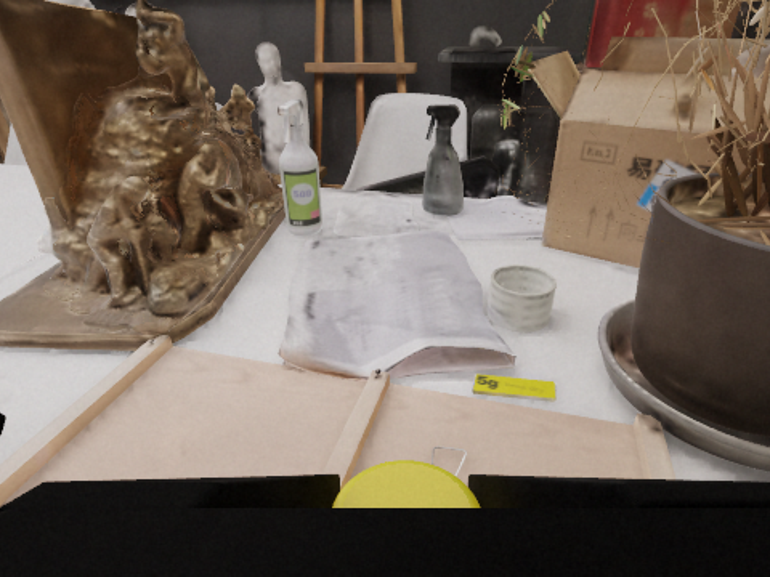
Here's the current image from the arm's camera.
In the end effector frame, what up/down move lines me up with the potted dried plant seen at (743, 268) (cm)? up: 6.1
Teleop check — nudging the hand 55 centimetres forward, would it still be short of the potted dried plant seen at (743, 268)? No.
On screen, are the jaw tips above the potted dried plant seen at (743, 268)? No.
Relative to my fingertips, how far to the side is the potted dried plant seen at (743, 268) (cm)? right: 27.3
